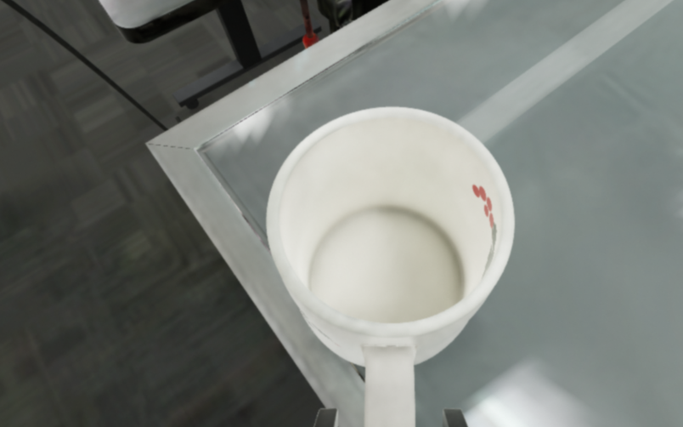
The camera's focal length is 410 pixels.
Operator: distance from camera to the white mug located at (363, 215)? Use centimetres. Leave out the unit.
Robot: 25.2
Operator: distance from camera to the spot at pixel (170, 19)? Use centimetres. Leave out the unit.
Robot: 36.7
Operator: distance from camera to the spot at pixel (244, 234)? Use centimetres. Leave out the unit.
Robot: 26.2
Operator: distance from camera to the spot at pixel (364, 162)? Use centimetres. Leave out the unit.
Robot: 19.7
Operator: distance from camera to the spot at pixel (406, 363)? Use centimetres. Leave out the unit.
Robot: 13.8
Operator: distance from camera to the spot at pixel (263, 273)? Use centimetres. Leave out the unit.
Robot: 25.1
